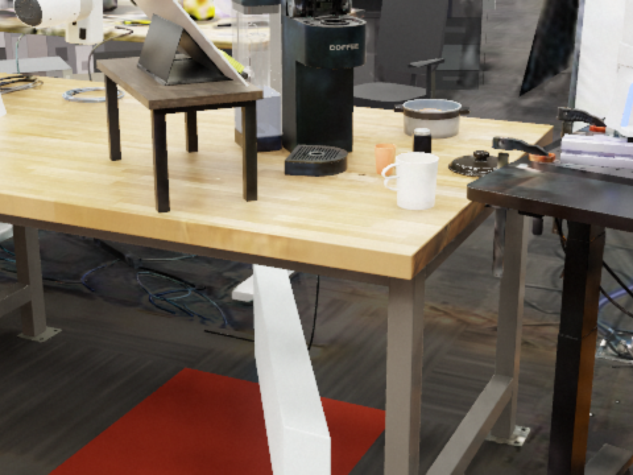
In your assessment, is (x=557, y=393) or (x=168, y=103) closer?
(x=168, y=103)

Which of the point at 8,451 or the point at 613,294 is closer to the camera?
the point at 8,451

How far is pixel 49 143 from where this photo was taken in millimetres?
2305

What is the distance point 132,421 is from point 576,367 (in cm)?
115.1

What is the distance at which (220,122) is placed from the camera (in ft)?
8.137

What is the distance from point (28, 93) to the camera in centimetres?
278.6

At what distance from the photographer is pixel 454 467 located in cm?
216.8

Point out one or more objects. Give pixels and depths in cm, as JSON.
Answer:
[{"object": "drip tray", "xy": [296, 161], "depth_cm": 205.4}, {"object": "dark brown small stool", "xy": [182, 102], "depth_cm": 180.0}, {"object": "white mug", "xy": [410, 176], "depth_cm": 184.5}, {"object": "grey pot", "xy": [450, 116], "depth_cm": 231.4}]

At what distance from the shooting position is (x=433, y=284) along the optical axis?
3530 mm

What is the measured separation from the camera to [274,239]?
5.763 feet

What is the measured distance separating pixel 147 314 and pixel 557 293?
127.6 cm

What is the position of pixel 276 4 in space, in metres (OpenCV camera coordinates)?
(-0.078, -0.453, 2.135)

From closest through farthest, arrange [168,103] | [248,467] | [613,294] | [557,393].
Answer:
[168,103], [557,393], [248,467], [613,294]

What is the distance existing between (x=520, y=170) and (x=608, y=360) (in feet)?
4.340

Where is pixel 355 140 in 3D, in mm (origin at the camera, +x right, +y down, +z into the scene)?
(82, -205, 2319)

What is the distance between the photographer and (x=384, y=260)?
5.529 ft

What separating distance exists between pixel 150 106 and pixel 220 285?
1.778 meters

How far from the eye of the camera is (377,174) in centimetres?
207.4
